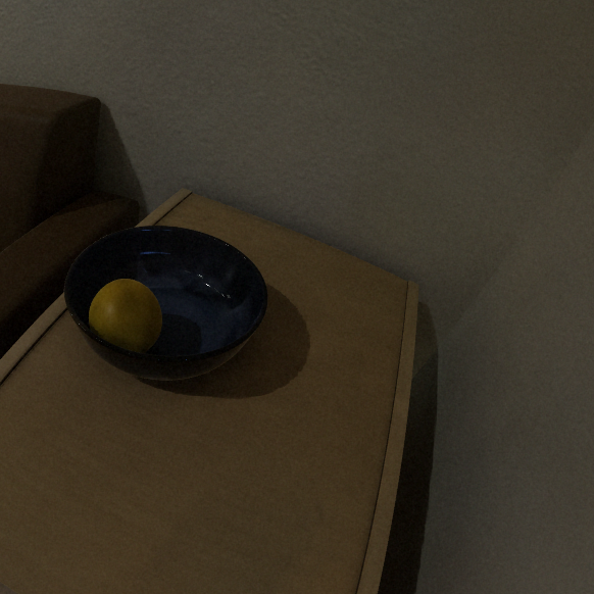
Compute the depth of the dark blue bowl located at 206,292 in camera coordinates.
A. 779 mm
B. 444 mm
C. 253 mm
B.
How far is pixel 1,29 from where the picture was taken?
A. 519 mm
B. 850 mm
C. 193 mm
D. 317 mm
A.
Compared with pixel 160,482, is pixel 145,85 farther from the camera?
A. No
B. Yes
B.
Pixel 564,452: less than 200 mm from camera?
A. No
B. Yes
A.
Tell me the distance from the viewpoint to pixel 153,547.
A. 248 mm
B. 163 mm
A.
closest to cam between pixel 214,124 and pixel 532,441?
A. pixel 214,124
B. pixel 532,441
B.
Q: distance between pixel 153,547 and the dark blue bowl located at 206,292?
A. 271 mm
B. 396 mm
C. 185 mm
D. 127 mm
A.
